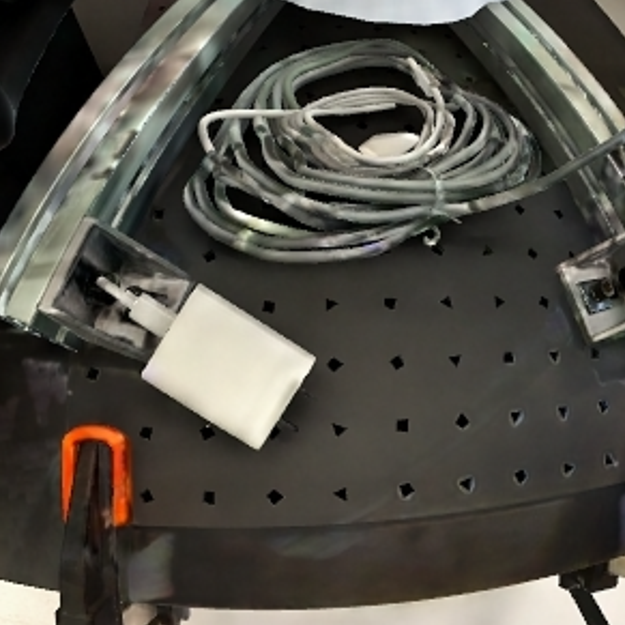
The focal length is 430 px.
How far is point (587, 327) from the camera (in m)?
0.16
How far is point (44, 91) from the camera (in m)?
0.16
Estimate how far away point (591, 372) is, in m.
0.17
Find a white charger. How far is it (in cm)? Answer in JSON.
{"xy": [237, 379], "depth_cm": 14.1}
